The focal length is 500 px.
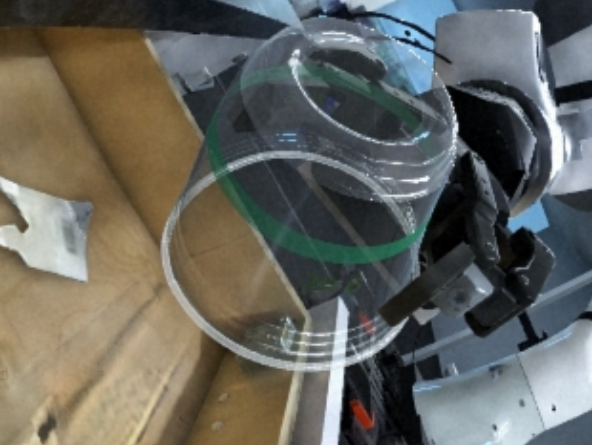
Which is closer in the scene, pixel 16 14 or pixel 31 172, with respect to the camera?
pixel 16 14

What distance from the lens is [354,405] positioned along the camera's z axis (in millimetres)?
494

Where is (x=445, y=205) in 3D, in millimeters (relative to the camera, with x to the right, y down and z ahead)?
(60, -7, 195)

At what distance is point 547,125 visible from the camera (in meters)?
0.258

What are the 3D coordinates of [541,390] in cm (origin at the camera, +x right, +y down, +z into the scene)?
(29.1, 20.0, 52.9)

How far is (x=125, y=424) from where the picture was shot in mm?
277

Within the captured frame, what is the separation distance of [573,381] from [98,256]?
0.527 metres

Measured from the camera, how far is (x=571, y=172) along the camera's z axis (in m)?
0.306

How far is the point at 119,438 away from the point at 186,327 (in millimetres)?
132

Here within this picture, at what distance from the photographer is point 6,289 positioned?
24.2cm

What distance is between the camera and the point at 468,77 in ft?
0.928

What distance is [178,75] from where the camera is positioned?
0.553 m

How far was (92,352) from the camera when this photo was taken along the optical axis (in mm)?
283

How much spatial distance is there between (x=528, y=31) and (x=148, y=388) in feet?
1.063

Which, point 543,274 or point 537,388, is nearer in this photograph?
point 543,274

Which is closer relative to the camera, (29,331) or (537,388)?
(29,331)
